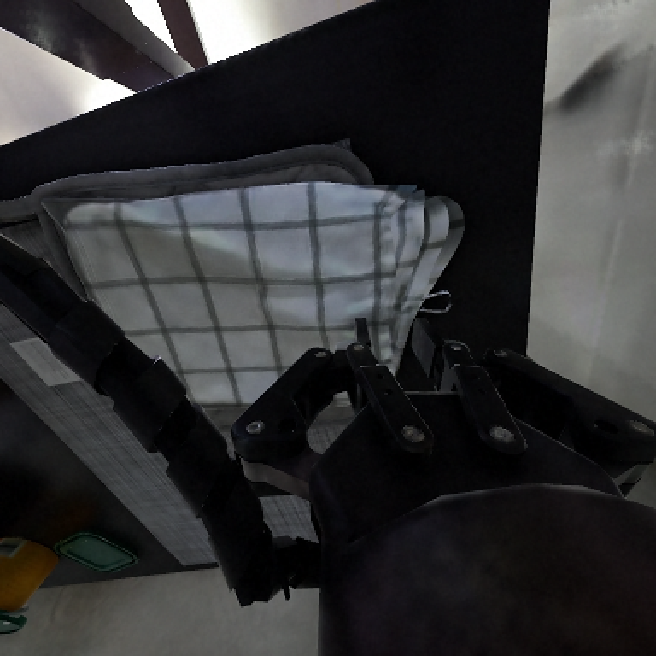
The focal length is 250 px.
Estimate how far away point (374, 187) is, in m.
0.15
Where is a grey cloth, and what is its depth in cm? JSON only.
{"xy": [192, 181], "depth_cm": 14.8}
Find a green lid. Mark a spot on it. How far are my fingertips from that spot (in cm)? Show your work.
Where the fingertips would meet: pixel (389, 331), depth ≈ 17.1 cm
Green lid: pixel (96, 557), depth ≈ 35.4 cm
Ahead = object depth - fingertip depth = 35.4 - 17.1 = 18.3 cm
Right of the fingertips ≈ -36.9 cm
Down from the fingertips ≈ 31.8 cm
Straight-line distance = √(ahead² + right² + down²) = √(18.3² + (-36.9)² + 31.8²) = 52.0 cm
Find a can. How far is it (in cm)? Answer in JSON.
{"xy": [11, 568], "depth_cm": 31.8}
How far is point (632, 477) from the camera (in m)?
0.08
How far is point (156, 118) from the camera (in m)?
0.14
